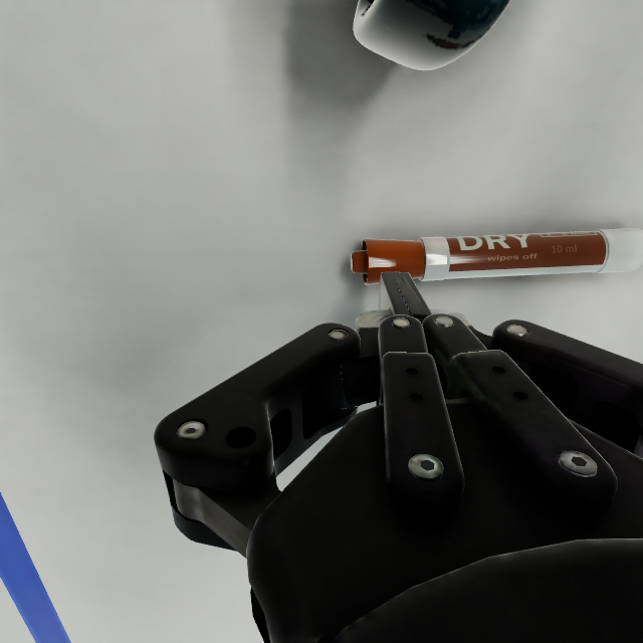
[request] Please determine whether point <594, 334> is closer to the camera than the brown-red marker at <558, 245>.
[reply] No.
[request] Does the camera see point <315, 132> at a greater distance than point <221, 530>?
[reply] Yes.
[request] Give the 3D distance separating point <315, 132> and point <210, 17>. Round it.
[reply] 5 centimetres.
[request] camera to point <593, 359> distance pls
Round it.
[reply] 11 centimetres.
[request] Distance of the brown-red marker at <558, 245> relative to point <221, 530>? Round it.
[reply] 16 centimetres.
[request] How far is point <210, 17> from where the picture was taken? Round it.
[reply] 15 centimetres.
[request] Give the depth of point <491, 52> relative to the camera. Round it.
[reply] 16 centimetres.
